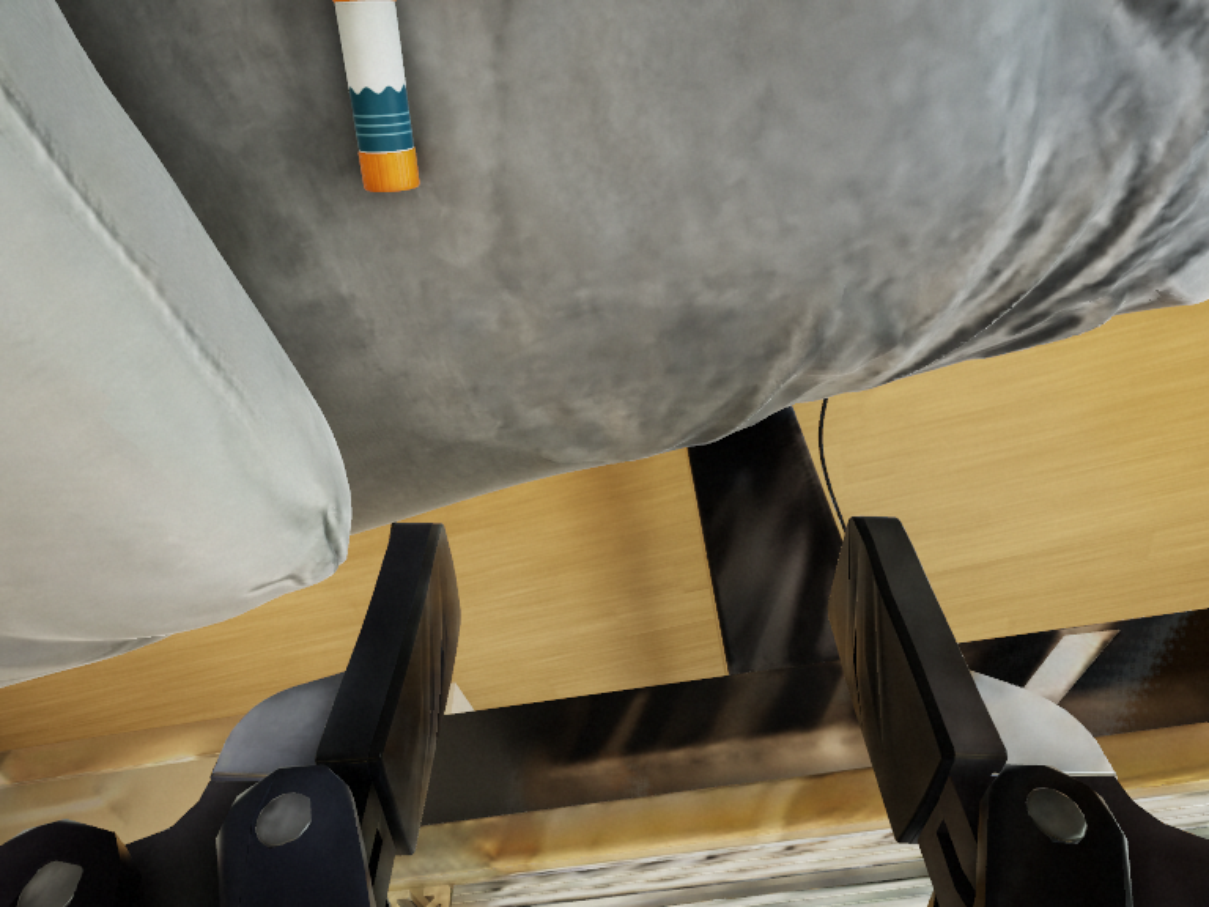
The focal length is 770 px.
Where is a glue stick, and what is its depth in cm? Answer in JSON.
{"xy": [373, 87], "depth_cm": 34.4}
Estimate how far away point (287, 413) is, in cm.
37.4
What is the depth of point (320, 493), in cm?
38.0
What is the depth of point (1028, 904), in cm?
6.5
